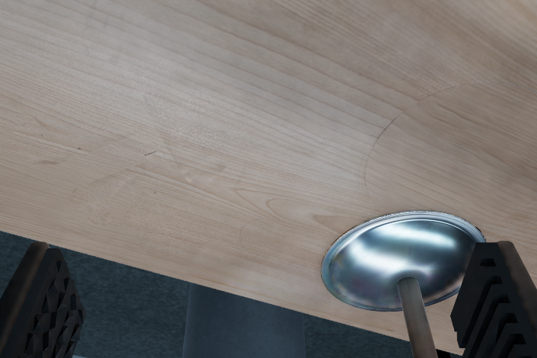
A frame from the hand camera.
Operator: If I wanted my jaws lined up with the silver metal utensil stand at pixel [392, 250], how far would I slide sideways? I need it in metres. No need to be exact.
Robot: Right 0.09 metres
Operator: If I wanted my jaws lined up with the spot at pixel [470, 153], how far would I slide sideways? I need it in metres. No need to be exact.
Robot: Right 0.14 metres
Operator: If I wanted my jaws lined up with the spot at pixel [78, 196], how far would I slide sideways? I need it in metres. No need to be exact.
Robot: Left 0.15 metres
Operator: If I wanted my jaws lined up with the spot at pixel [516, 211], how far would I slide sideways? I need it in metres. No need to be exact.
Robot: Right 0.19 metres
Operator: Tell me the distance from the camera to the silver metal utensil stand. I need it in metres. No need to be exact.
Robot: 0.44 metres
